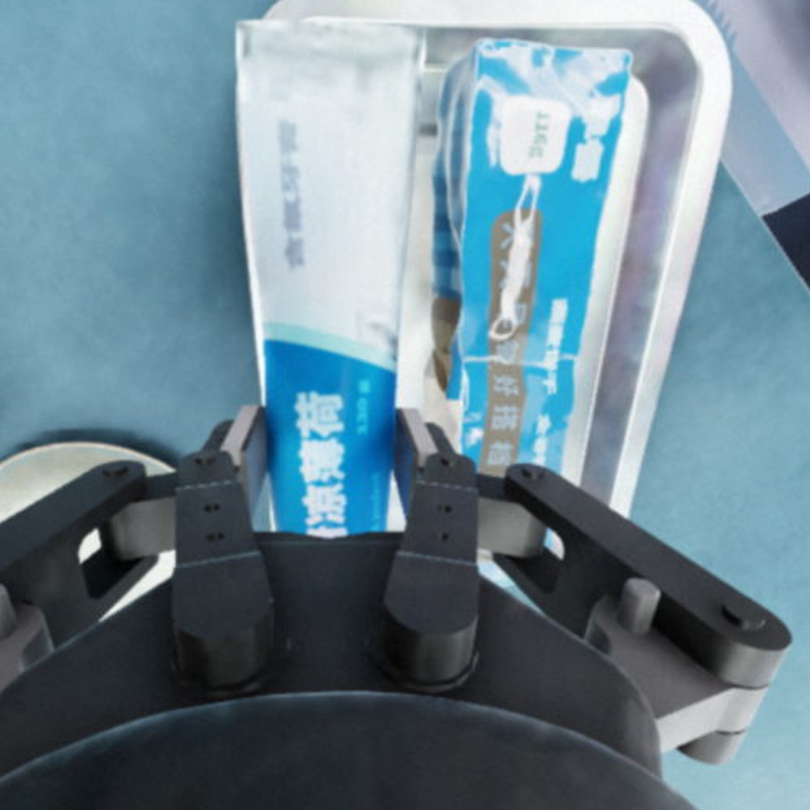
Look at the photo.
Tell me whether the jaws would still fall short of the blue box located at (537,122) once pushed 2cm along their axis.
[A] Yes [B] No
A
what's the side-to-side gap from the fingers to the blue box located at (537,122)
[A] 6.6cm left [B] 6.6cm right
B
